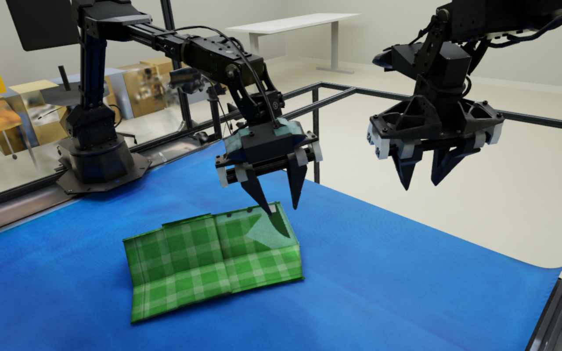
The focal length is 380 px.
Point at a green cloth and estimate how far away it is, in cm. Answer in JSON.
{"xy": [166, 270], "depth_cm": 61.0}
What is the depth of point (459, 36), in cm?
31.3
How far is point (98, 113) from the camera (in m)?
0.834
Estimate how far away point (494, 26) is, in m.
0.278
